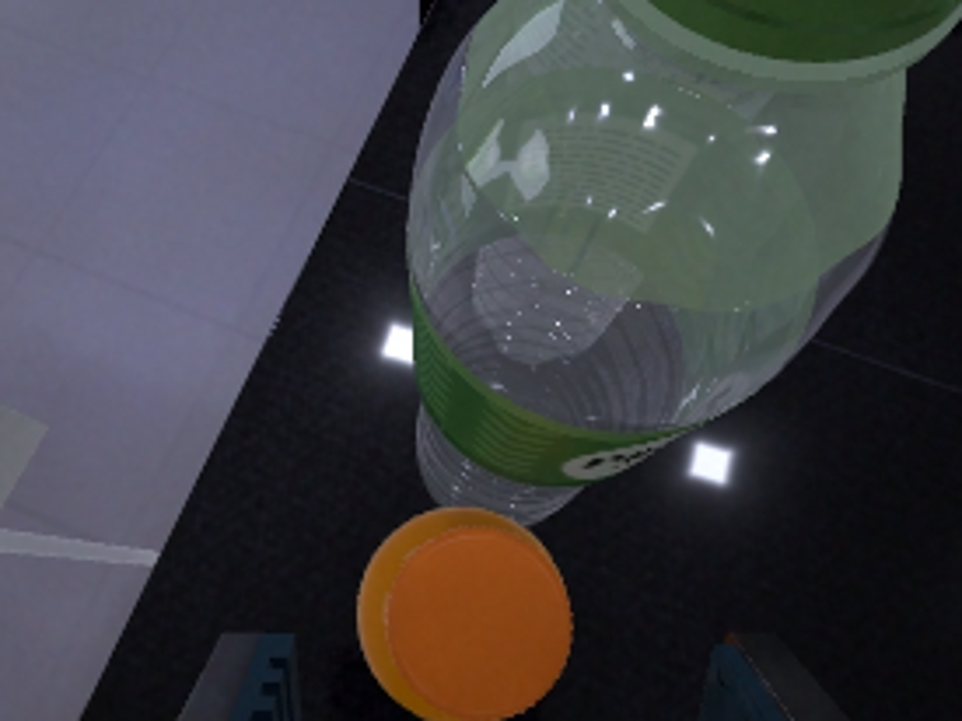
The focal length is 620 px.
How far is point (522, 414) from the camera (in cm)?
9.2
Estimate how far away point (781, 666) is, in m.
0.070
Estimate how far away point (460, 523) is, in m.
0.124
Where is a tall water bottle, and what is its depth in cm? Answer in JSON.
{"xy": [683, 218], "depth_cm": 5.9}
